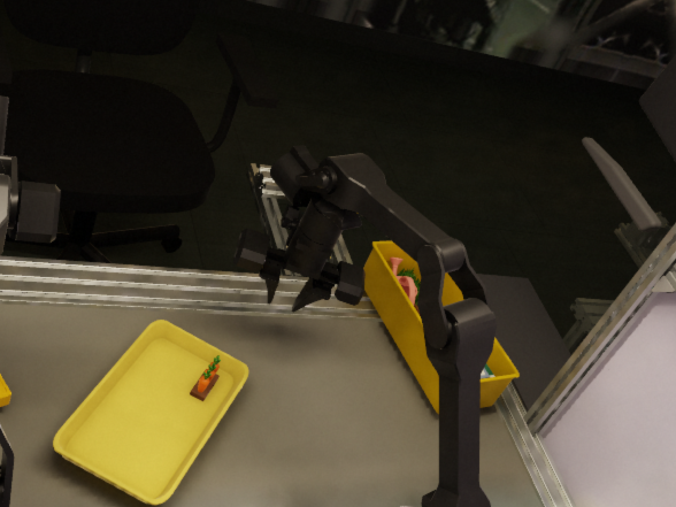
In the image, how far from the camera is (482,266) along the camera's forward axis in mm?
3115

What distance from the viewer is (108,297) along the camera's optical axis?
1337 mm

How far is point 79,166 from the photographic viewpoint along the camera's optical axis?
1.966m

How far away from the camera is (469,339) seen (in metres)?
1.020

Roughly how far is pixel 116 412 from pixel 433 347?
435mm

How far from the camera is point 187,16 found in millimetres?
2214

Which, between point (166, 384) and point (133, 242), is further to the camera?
point (133, 242)

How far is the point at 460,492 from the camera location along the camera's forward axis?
106.9 cm

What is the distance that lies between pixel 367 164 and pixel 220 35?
1157 millimetres

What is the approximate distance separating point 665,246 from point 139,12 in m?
1.438

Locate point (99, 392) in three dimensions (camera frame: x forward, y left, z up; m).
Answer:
(1.167, 0.310, -0.181)

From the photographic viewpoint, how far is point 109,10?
2.123m

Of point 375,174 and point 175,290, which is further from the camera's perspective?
point 175,290

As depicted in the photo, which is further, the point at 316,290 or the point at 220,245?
the point at 220,245

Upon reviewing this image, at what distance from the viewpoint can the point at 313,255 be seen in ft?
3.971

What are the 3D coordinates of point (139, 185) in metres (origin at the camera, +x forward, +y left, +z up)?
(1.991, 0.439, 0.150)

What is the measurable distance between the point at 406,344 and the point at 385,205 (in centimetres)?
41.7
